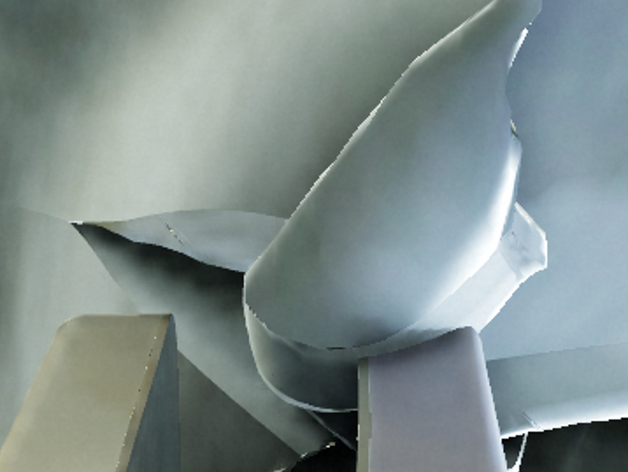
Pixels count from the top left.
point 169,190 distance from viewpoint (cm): 11.8
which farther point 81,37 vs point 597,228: point 81,37
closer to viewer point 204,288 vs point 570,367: point 570,367
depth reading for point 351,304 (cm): 8.3
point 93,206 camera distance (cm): 13.9
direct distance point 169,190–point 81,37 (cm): 4.5
